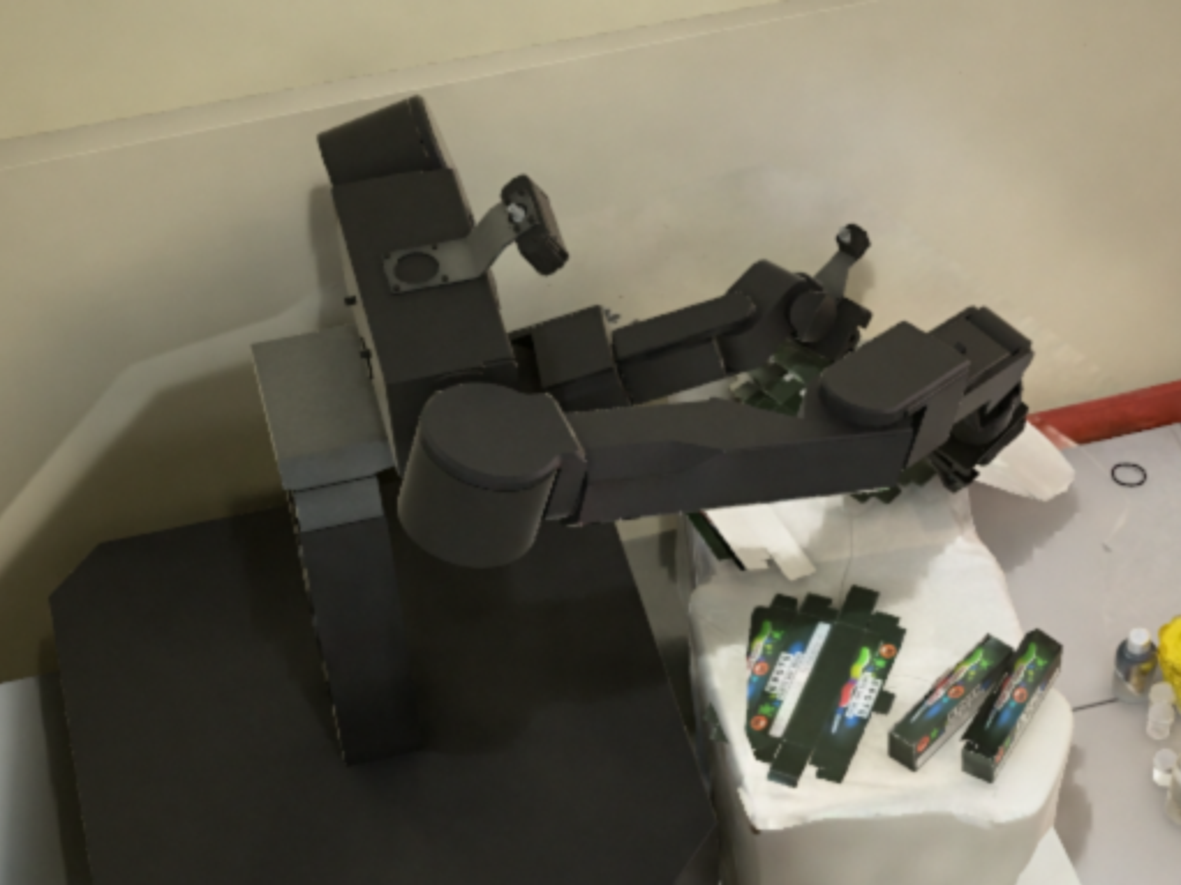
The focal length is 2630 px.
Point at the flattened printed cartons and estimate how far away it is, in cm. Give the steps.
Position in the image: (807, 680)
Endpoints: (746, 684), (882, 688)
Span in pixels = sqrt((882 - 746)^2 + (688 - 684)^2) = 136 px
Actual span: about 13.7 cm
Distance = focal length * actual span / span in pixels = 2630 * 13.7 / 136 = 264.9 cm
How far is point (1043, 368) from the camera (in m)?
3.16
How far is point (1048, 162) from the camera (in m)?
2.91
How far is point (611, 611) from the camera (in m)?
2.78
